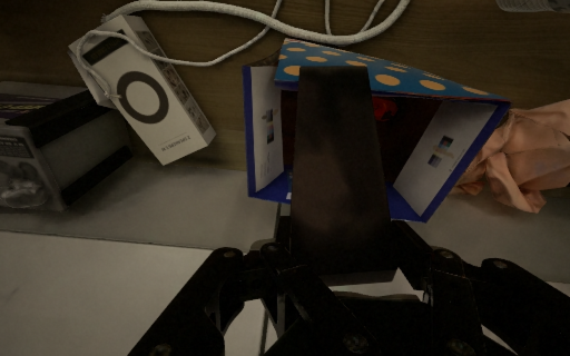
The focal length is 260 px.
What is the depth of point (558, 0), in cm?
29.6
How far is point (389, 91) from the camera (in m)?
0.259
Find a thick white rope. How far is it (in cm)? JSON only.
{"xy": [134, 6], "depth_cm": 42.1}
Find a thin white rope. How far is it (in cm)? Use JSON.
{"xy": [80, 47], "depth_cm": 41.3}
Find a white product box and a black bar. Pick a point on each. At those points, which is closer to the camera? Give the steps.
White product box: pixel (140, 83), depth: about 44.1 cm
Black bar: pixel (353, 206), depth: about 16.4 cm
Comparison: 16.4 < 44.1
Closer to the camera: black bar
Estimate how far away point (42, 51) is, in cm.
48.0
